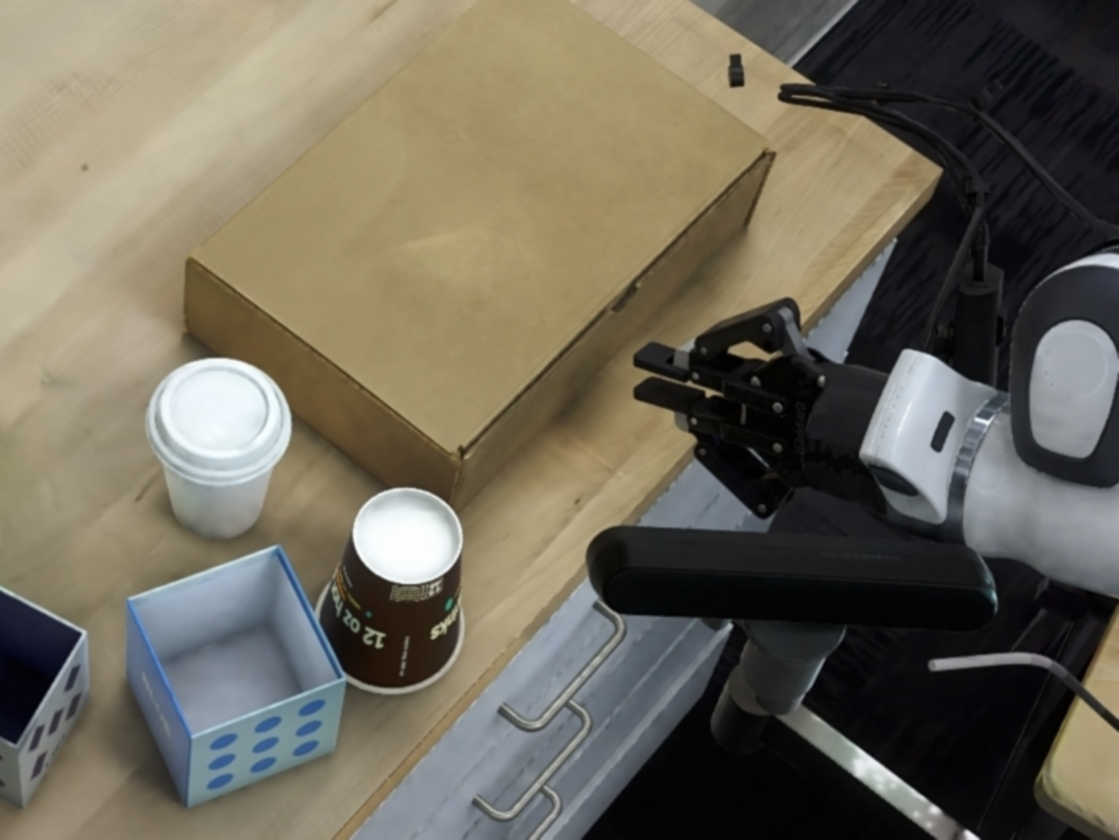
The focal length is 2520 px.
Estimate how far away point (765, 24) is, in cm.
294.7
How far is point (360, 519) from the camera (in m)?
1.406
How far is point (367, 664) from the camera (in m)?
1.443
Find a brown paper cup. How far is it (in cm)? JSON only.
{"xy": [396, 625], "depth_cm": 140.8}
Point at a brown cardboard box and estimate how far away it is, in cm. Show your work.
Pixel: (375, 301)
Edges: (351, 111), (604, 365)
Span in pixels = √((604 − 351)² + (365 − 111)²) = 359 px
True span ≈ 22.4 cm
Distance = focal length × true span / span in pixels = 2520 × 22.4 / 359 = 157.2 cm
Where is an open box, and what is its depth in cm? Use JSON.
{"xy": [21, 684], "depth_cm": 143.5}
